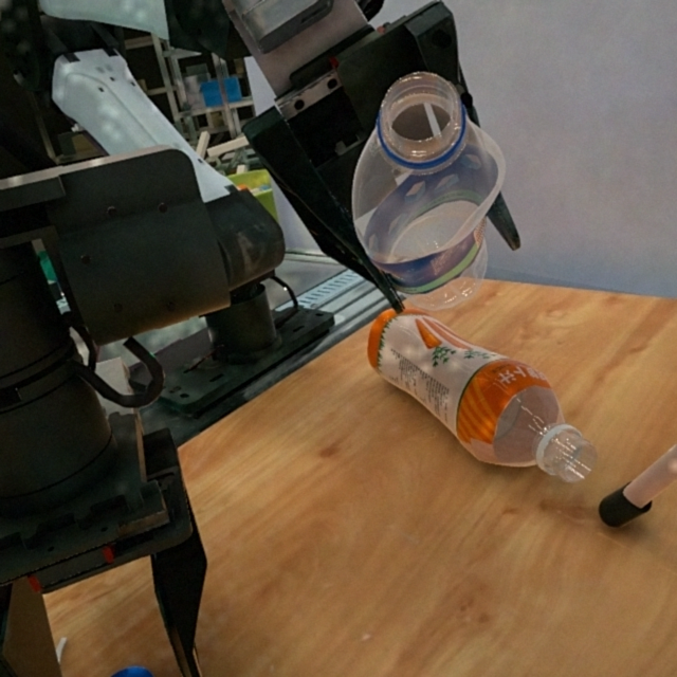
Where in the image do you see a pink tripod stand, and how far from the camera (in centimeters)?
[630,506], 32.1 centimeters

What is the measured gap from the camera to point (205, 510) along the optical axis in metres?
0.415

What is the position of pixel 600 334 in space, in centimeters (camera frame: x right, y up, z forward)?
(23.3, 0.3, 54.4)

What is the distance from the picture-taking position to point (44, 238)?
8.76 inches

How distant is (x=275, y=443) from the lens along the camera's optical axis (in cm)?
47.4

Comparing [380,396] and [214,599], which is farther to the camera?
[380,396]

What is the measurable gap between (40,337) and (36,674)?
145 mm

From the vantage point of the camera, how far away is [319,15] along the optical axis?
288 millimetres

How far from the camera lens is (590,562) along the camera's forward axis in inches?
12.66

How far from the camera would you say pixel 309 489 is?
0.416 metres

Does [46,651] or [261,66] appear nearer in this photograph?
[46,651]

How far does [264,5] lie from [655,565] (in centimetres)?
32.6

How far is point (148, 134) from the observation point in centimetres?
54.0

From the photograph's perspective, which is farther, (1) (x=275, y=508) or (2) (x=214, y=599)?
(1) (x=275, y=508)

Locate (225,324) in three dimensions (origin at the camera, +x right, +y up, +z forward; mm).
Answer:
(-103, 13, 559)

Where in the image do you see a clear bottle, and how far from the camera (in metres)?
[422,151], 0.202 metres

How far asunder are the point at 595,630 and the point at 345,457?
20.1cm

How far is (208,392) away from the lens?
531mm
